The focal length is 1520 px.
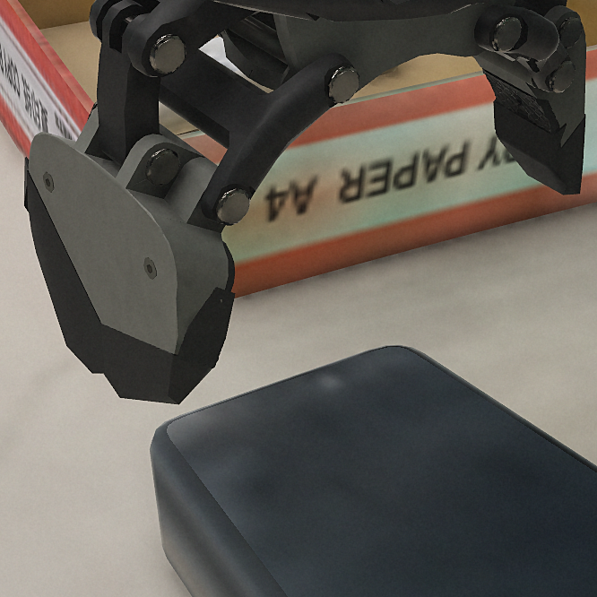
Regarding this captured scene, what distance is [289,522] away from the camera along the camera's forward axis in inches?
14.11

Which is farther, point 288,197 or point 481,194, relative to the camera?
point 481,194

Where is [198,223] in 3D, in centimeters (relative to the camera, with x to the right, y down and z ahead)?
(-2.0, -1.5, 30.3)

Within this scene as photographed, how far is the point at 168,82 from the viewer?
1.032ft

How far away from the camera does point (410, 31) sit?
0.314 meters

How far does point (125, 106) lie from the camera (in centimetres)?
29.5

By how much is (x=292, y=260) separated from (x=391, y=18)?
0.296m

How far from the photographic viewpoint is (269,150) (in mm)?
297

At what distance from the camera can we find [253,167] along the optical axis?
0.297 m

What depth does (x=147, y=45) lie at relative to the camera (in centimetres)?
28.6

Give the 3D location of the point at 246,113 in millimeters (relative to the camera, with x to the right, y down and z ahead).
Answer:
(-10, -37, 299)

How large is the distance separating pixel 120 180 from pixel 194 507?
4.08 inches

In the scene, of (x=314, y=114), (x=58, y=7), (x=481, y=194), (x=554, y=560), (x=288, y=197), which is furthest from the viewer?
(x=58, y=7)

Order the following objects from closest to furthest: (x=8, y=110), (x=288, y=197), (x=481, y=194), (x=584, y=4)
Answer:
(x=288, y=197) < (x=481, y=194) < (x=584, y=4) < (x=8, y=110)

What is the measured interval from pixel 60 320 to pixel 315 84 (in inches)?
3.28

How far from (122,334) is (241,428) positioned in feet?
0.277

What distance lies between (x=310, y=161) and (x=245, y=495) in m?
0.179

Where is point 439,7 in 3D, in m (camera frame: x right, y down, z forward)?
(0.023, -0.048, 0.249)

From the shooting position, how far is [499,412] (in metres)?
0.393

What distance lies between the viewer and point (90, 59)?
29.76 inches

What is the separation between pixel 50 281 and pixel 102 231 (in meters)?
0.031

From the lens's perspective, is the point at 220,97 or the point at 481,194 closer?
the point at 220,97
